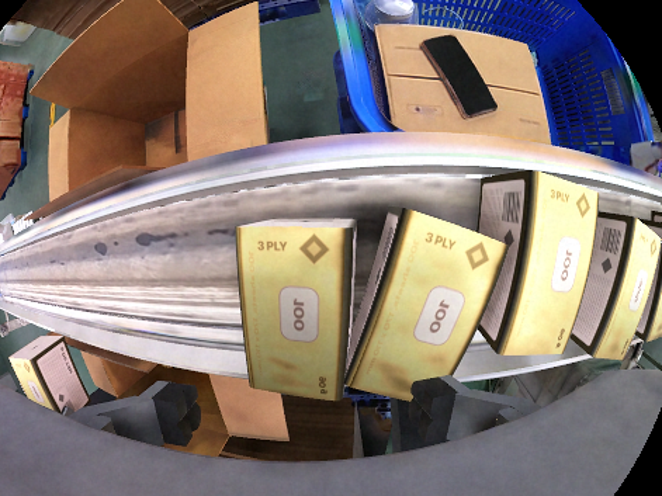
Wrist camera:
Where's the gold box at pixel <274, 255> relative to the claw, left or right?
Left, no doubt.

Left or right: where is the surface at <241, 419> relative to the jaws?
Easy: left.

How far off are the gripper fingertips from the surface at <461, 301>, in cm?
Estimated at 10.5 cm.

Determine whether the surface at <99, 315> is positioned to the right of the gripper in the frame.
Nope.

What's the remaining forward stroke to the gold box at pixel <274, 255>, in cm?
6.5 cm ahead.

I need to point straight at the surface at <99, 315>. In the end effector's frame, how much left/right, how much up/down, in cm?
It's 32.4 cm left and 2.9 cm down in the gripper's frame.

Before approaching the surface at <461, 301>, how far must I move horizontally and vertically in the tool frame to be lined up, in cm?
Aligning the claw with the surface at <461, 301> in the gripper frame takes 9.0 cm right and 2.9 cm up.

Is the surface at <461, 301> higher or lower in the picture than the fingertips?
In the picture, the surface at <461, 301> appears higher than the fingertips.

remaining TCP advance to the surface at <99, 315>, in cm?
The surface at <99, 315>: 24.6 cm.

